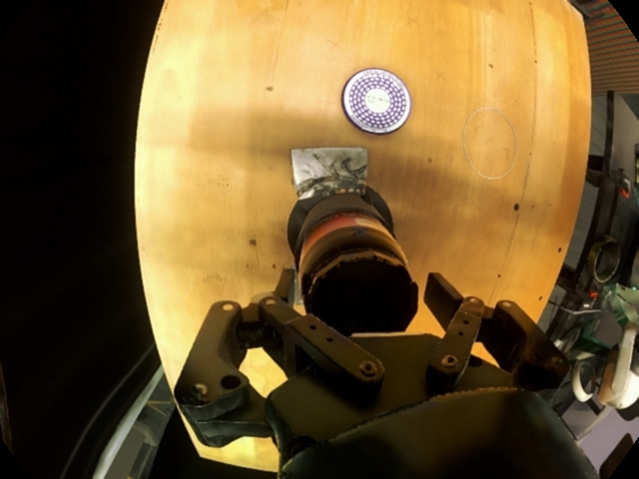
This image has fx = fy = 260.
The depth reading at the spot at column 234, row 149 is 228 mm.
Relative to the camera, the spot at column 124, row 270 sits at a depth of 509 mm.
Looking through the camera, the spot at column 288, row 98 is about 214 mm away.
